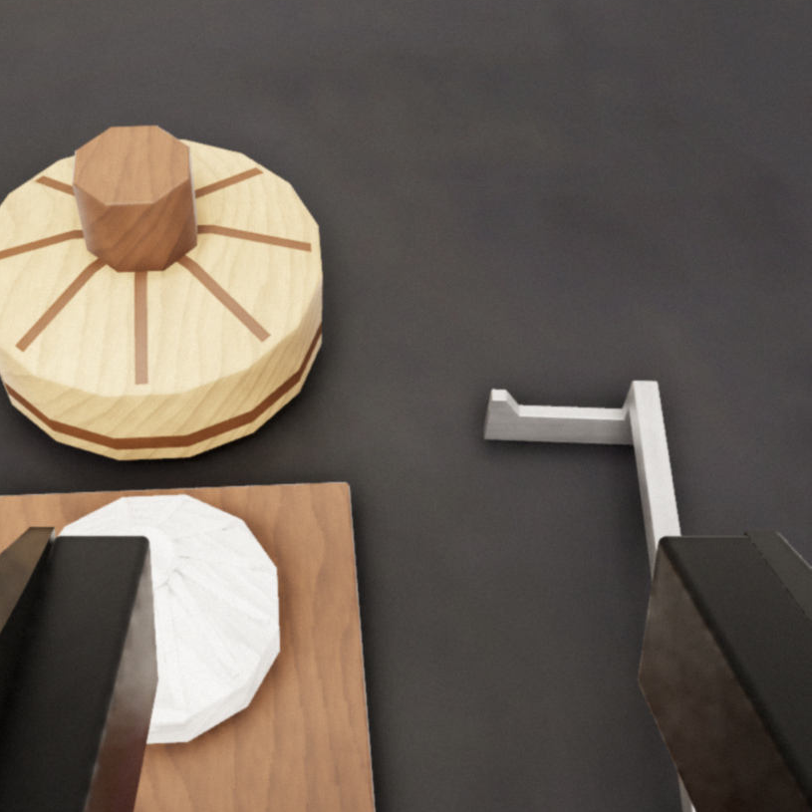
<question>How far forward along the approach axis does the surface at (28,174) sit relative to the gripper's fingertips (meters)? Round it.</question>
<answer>0.19 metres in the pointing direction.</answer>
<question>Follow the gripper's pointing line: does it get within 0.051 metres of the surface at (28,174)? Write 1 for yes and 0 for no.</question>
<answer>0</answer>
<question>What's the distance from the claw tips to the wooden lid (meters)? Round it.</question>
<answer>Close to 0.13 metres.</answer>
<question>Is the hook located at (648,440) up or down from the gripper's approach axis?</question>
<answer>You'd move down.</answer>
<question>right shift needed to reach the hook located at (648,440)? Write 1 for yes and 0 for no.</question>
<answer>1</answer>
